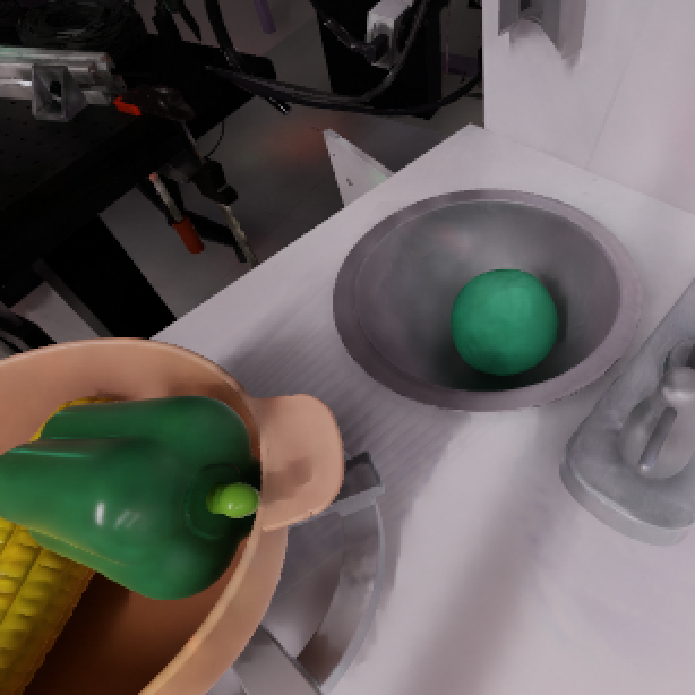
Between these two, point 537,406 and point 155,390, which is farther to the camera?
point 537,406

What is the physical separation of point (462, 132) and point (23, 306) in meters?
1.719

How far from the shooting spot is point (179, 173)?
0.701 m

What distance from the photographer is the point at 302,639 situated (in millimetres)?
192

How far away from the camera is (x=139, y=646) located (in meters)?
0.171

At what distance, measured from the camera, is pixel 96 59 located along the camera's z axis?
73.0cm

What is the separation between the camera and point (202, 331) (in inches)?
12.09

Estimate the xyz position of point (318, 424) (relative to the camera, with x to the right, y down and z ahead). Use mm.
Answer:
(-4, 24, 155)

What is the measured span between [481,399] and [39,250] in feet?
1.704

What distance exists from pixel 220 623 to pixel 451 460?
12.2 cm

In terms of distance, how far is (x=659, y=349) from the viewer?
0.216m

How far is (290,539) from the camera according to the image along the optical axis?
0.219 metres

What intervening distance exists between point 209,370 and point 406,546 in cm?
9.7

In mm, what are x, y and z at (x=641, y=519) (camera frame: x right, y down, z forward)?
(109, 65, 170)

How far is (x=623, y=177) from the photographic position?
0.315m
